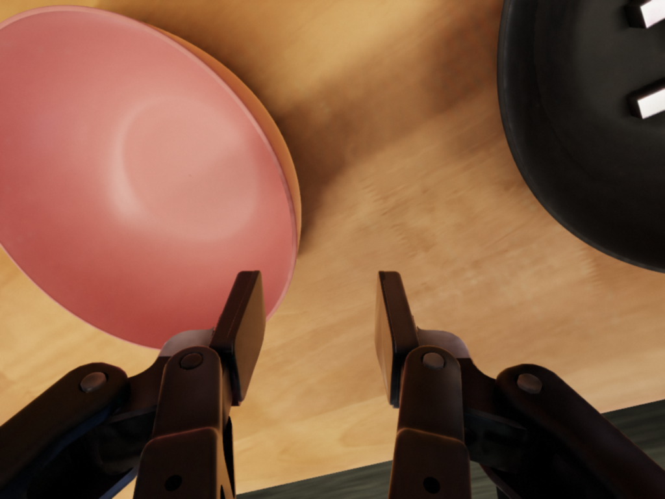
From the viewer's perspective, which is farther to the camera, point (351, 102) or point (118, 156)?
point (118, 156)

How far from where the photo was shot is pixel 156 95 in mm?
217

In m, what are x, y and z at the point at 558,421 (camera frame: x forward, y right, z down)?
(0.072, 0.042, 0.032)

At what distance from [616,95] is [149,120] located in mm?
238

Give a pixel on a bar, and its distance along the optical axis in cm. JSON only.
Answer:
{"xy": [639, 106], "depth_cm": 16.5}

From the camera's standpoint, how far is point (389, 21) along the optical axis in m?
0.181

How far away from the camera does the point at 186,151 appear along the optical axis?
0.757 feet

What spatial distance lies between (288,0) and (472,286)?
0.606ft

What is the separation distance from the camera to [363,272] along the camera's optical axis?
0.250 meters

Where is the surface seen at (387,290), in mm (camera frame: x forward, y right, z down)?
(114, 16, 12)

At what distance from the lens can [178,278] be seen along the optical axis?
0.848 feet

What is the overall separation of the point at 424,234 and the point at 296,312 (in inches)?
4.20

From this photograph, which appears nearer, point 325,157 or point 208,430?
point 208,430

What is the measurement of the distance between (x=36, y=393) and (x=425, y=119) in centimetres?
45.4

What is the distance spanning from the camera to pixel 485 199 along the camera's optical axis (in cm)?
21.2

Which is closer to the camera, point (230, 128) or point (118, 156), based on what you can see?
point (230, 128)

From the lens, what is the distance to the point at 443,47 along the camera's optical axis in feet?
0.597

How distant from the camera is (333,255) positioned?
0.248 meters
